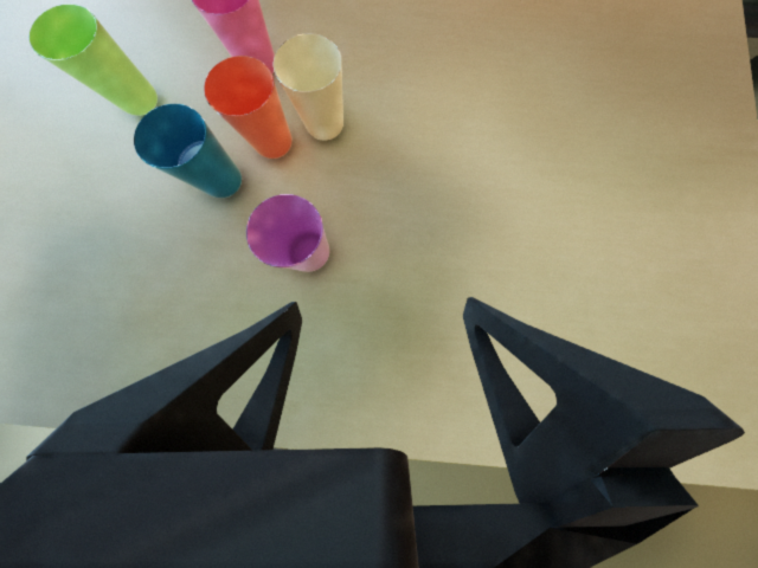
Input: Please report the left/right offset of the spot at [567, 277] from the gripper. I need it in centimetres. Leave out the unit. Positive means right.
Output: +26.1
Input: The red-orange plastic cup at [255, 108], left of the hand or right of it?
Output: left
Input: Which way must you shift to be aligned with the blue plastic cup at [194, 162]: left or right?
Output: left
Input: Distance from the end of the fingers to the purple plastic cup at [295, 230], please. I need it in centimetres. Leave out the unit.
Output: 21.8
Input: Give the horizontal offset in the image from the fingertips to the cream plastic cup at [313, 64]. I need it in centimetres. Leave out the unit. Positive means right.
Output: -8.2
Input: Is it the spot at [179, 341] or the spot at [403, 89] that's closer to the gripper fingers?
Output: spot at [179, 341]
